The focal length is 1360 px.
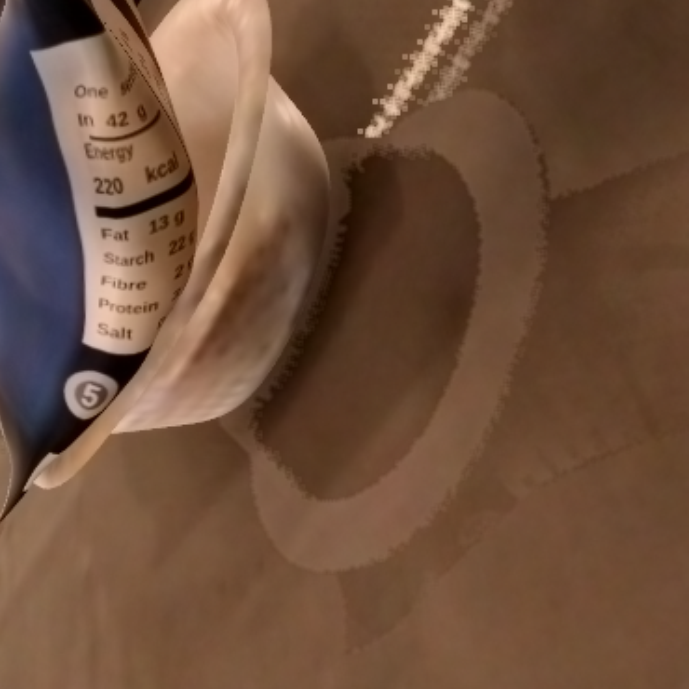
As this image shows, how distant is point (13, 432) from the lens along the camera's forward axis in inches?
12.82

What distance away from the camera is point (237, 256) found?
325 mm

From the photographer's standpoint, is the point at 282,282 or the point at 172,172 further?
the point at 282,282

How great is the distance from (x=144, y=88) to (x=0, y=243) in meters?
0.062

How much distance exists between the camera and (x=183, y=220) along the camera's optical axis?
28.6 centimetres

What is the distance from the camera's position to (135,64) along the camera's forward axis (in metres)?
0.270

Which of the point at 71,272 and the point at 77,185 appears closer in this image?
the point at 77,185

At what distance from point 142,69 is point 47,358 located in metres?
0.073

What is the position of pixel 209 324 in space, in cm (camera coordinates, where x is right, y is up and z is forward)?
(-3.3, 0.5, 32.9)

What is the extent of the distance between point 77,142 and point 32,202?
1.03 inches

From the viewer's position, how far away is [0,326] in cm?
32.0

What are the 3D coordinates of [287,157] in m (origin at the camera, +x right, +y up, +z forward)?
(-0.014, 0.047, 0.341)

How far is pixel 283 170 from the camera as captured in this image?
339 millimetres

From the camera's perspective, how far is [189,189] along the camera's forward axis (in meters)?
0.283

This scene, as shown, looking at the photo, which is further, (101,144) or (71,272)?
(71,272)

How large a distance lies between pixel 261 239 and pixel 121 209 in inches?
2.46

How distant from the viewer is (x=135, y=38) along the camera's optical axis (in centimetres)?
29.2
